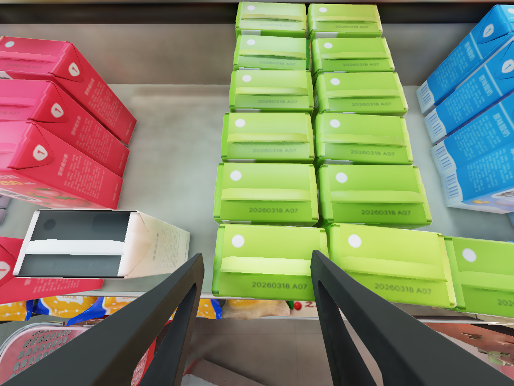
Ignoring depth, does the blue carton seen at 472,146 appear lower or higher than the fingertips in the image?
higher

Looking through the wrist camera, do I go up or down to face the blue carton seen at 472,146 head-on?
up

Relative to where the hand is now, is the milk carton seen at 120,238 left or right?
left

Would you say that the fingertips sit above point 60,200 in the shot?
no

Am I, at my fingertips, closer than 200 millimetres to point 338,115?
yes

